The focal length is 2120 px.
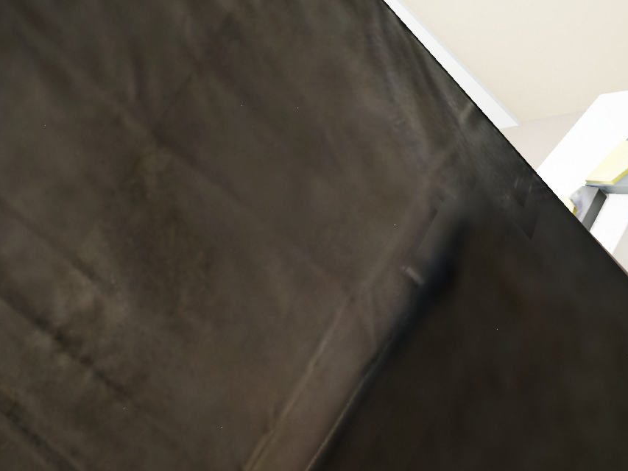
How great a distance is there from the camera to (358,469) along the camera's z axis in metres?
2.759

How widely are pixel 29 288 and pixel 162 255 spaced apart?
0.641 ft

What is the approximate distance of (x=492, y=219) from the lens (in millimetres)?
2916

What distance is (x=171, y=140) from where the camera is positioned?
8.727 ft

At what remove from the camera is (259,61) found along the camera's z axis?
2.746 metres

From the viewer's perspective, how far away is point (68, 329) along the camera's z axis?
253.3cm

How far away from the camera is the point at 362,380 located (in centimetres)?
276.9

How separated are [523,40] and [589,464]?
1.767m

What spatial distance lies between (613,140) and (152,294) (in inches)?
58.40

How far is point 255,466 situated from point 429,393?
28.7 cm

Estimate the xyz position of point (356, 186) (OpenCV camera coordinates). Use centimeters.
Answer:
(5.6, -6.4, 279.1)

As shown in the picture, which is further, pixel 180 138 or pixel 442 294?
pixel 442 294

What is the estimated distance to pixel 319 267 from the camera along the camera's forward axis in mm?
2746

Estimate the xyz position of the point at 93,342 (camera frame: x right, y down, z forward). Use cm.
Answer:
(-26.6, 12.9, 255.0)

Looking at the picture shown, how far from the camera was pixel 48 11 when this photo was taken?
8.469 feet

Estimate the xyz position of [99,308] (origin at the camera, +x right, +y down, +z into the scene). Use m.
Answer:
(-0.259, 0.089, 2.561)

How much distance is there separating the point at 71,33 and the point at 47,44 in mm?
39

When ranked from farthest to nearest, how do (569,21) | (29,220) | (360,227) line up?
1. (569,21)
2. (360,227)
3. (29,220)

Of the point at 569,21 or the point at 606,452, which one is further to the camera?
the point at 569,21

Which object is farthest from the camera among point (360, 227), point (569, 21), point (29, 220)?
point (569, 21)

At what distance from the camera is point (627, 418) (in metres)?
3.061

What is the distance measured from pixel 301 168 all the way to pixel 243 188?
9.3 centimetres
